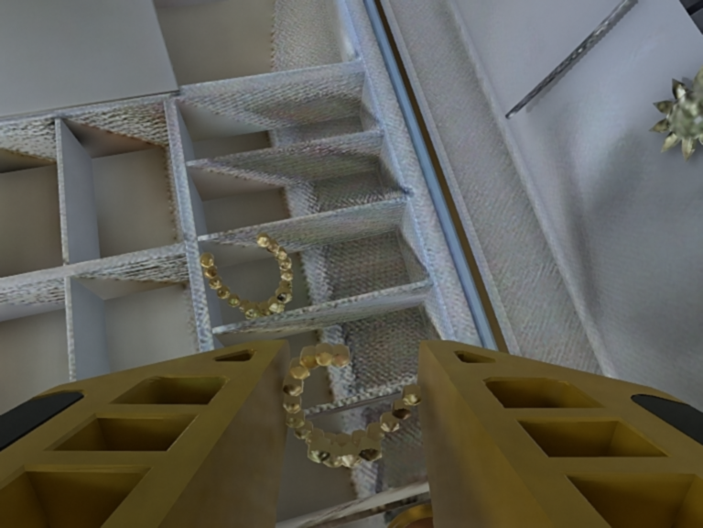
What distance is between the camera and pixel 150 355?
0.137 m

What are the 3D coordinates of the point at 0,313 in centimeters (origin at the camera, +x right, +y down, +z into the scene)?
(-9.6, 1.3, 13.1)

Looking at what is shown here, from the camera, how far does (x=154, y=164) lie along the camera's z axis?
0.519ft

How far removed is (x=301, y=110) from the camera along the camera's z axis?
6.34 inches

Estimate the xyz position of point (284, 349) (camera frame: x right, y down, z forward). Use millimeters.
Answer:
(-11, 15, 82)

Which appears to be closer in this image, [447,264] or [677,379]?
[677,379]

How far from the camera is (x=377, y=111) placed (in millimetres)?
147

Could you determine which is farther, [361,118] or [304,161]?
[361,118]

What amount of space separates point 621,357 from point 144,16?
0.161 m

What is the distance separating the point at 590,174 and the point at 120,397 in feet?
0.347

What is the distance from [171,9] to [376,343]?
14.6 centimetres

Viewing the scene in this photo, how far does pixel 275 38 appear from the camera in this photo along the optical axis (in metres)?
0.181

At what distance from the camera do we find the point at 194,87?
0.144 metres

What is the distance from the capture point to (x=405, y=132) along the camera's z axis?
0.472 feet

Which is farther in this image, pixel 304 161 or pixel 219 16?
pixel 219 16

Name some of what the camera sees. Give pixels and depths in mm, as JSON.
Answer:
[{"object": "gold hoop earring", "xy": [313, 356], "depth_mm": 74}]

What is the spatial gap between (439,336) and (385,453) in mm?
35

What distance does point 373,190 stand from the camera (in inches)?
6.34
